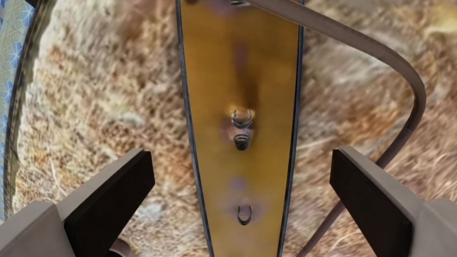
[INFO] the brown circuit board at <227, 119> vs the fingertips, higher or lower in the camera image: Higher.
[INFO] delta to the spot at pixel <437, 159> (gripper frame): Right: 0.115 m, then down: 0.012 m, then forward: 0.037 m.
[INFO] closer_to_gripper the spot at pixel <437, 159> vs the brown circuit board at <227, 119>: The brown circuit board at <227, 119>.
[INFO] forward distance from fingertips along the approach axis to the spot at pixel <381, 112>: 0.028 m.
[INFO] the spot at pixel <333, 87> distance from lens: 0.099 m.
